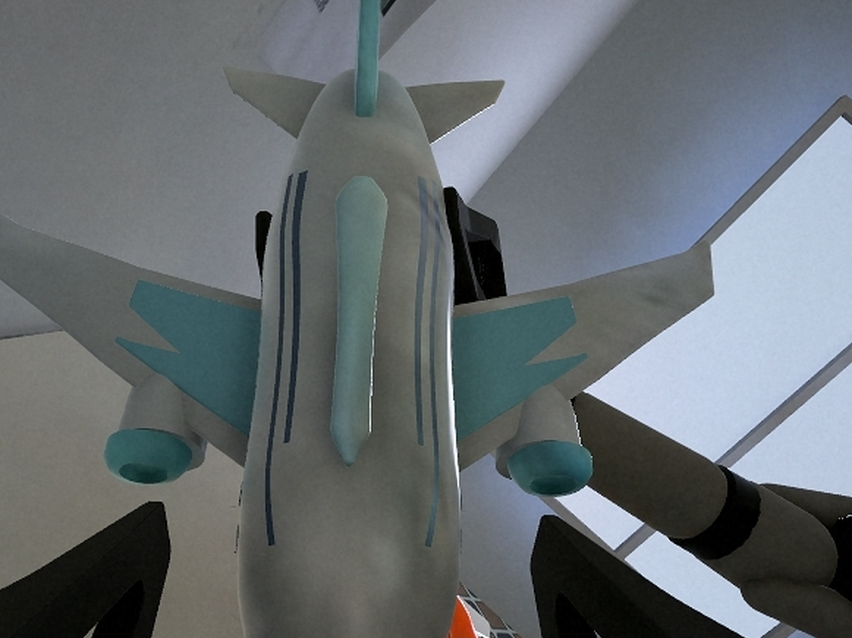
Operator: Is point column 695, row 525 less than 530 millimeters away from the gripper tips or not?
Robot: yes
Operator: Which direction and how far sideways to align the fingertips with the white toy airplane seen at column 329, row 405?
Robot: Something like 5 millimeters to the left.
Operator: In the wrist cam, what up/down offset separates the end effector's pointing axis from the white toy airplane?
Robot: 22 millimeters up in the tool frame.
